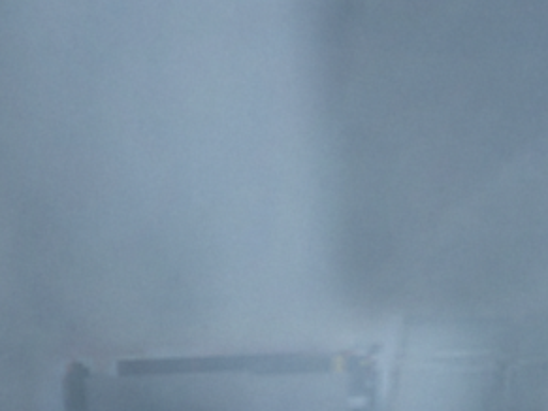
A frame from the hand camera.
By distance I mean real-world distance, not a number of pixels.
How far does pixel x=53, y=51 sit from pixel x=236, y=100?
That's roughly 2.3 centimetres.
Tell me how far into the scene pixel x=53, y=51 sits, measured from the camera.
10.1 centimetres.
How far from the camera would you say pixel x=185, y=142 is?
10.6 centimetres from the camera.
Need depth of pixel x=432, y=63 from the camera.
Roughly 10.7 centimetres from the viewpoint.
